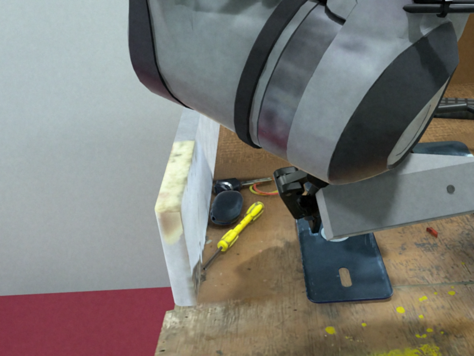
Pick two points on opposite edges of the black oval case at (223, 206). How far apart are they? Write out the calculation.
Physical span: about 3.6 cm
Endpoints: (211, 205), (242, 209)
Span in pixels = sqrt((242 - 211)^2 + (209 - 205)^2) = 31 px
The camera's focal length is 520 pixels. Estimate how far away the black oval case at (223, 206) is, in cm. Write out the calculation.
Depth = focal length * physical span / span in pixels = 520 * 3.6 / 31 = 60.4 cm
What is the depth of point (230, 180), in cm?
67.2
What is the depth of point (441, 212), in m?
0.372
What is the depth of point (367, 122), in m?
0.250
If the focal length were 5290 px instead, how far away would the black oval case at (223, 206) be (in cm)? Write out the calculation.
Depth = focal length * physical span / span in pixels = 5290 * 3.6 / 31 = 614.3 cm
